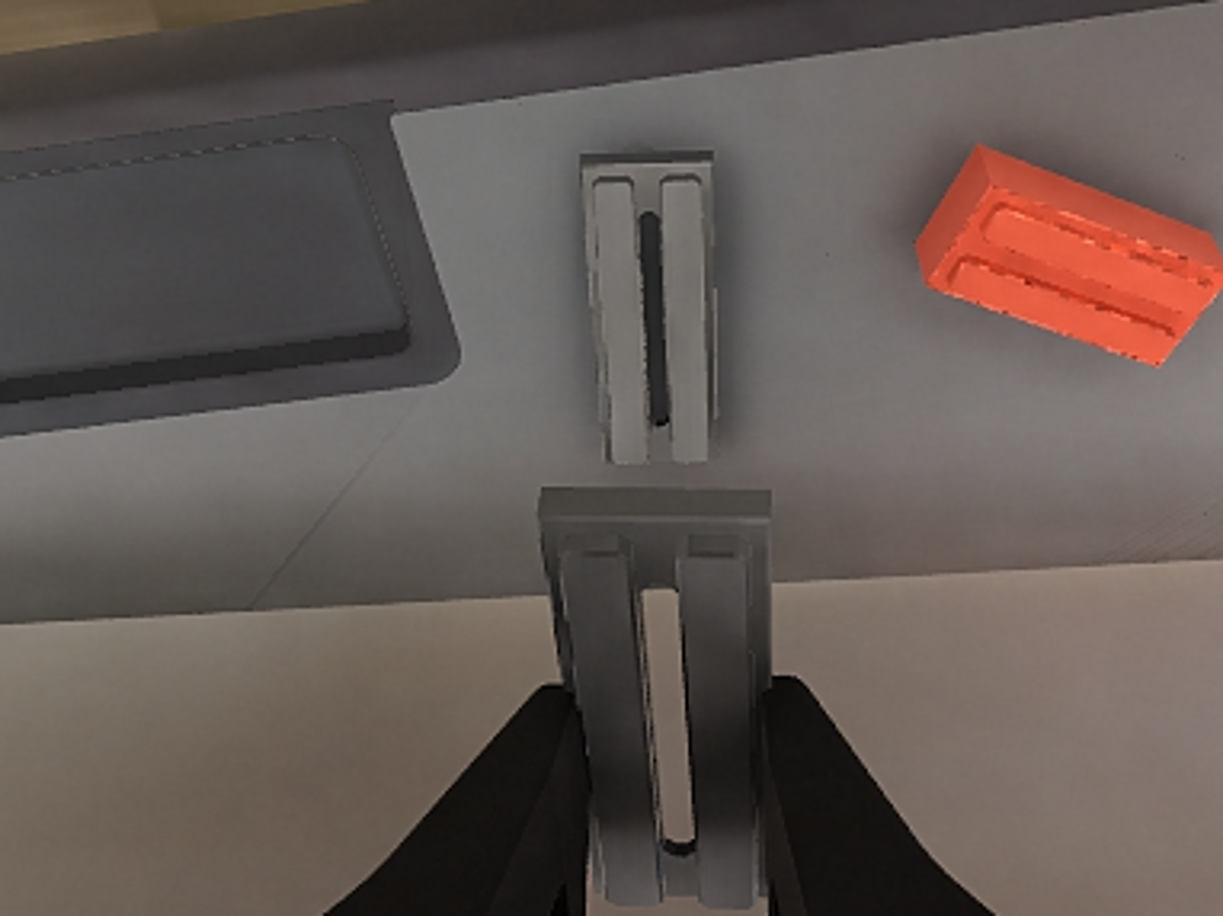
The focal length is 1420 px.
Question: How much length does the coral brick have (cm)? Tell me briefly.
Answer: Estimated 3.4 centimetres.

Question: Can you see whether the grey slotted bar @ <606, 658> or the coral brick is farther from the camera? Tell me briefly.
Answer: The coral brick is further.

Question: Can you estimate how far the coral brick @ <997, 203> is from the grey slotted bar @ <606, 658> (cm)? Tell me briefly.
Answer: My estimate is 8.3 centimetres.

